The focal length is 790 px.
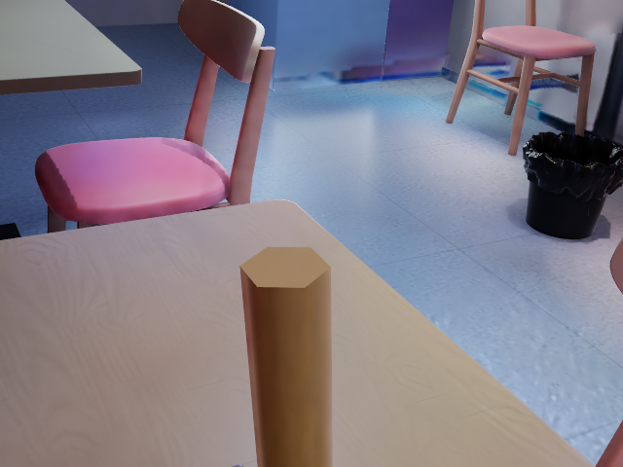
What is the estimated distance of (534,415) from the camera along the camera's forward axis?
59.2 cm

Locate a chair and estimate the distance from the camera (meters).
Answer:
[173, 165], 1.752 meters

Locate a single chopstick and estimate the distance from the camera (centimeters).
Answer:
[302,419], 7.1 centimeters

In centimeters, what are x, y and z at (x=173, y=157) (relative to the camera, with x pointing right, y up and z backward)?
(-31.4, 17.4, -179.9)

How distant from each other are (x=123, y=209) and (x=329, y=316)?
1542 mm

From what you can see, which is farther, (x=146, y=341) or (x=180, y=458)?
(x=146, y=341)

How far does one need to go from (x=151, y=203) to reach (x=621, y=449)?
3.284 ft

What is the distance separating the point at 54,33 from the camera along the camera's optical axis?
153.3 centimetres

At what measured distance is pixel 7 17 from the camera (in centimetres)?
163.2

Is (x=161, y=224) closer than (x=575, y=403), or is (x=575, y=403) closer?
(x=161, y=224)

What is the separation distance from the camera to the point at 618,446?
0.929 metres

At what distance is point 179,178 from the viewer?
1.693m

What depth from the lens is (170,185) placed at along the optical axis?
5.445ft

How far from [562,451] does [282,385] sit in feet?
1.770

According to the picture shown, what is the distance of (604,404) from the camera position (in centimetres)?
181.8

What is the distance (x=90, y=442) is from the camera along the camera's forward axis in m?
0.531

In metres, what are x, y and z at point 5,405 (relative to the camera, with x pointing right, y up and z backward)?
(-0.217, -0.122, -0.558)

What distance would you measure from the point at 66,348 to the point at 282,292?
1.956ft
